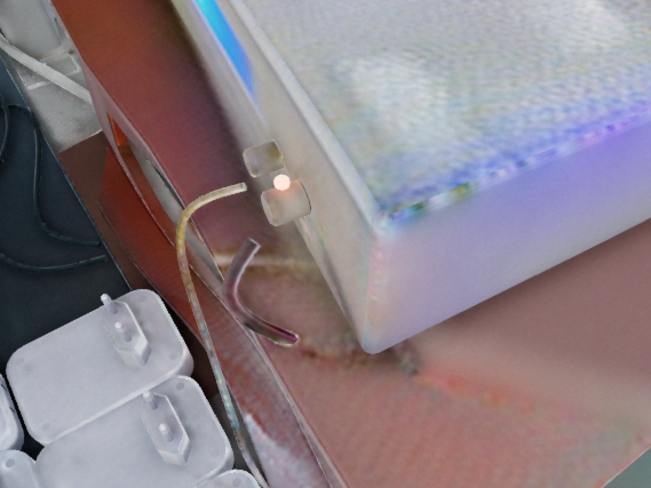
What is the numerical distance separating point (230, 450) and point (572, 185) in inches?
8.95

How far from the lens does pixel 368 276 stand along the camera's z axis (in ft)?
0.699

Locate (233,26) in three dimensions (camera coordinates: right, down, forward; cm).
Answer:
(-3.5, -8.4, 25.8)

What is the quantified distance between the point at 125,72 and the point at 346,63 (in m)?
0.175

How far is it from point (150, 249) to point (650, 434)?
31.0cm

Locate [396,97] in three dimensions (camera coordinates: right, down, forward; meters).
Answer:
(0.023, -0.048, 0.212)

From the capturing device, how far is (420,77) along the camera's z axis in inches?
8.58

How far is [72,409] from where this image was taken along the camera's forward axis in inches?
14.39

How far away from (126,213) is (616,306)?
31.6 cm

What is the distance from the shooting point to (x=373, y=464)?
24.3cm

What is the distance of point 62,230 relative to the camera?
0.454 meters

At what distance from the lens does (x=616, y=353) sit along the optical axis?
0.842 ft

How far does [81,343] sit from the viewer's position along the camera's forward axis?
385 millimetres

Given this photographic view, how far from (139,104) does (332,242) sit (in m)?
0.155

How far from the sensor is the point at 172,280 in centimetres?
42.0

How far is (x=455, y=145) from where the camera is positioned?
20.0cm

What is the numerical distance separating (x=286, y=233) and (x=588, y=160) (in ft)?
0.441

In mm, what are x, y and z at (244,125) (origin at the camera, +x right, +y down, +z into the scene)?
(-37, -56, 315)
